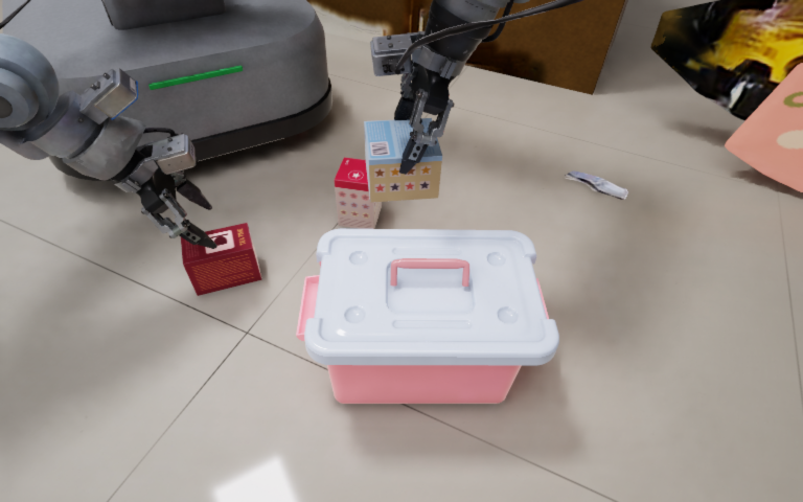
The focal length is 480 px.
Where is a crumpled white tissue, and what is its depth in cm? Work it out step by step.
Location: (616, 191)
Edges: (566, 174), (627, 194)
Size in pixels = sqrt((627 - 566)^2 + (194 - 174)^2) = 64 px
Physical size: about 12.6 cm
Depth = focal length * physical size / size in pixels = 480 * 12.6 / 64 = 94.5 cm
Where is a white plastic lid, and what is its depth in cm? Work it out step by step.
Location: (404, 320)
Edges: (317, 297), (541, 297)
Size in pixels = 541 - 317 = 224 px
Physical size: about 26.4 cm
Depth = focal length * physical size / size in pixels = 480 * 26.4 / 224 = 56.6 cm
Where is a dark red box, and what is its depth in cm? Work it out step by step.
Location: (232, 240)
Edges: (185, 267), (254, 250)
Size in pixels = sqrt((254 - 185)^2 + (267 - 250)^2) = 71 px
Physical size: about 10.5 cm
Depth = focal length * physical size / size in pixels = 480 * 10.5 / 71 = 71.0 cm
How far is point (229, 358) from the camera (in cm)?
70.4
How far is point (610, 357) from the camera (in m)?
0.723
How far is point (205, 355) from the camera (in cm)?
70.7
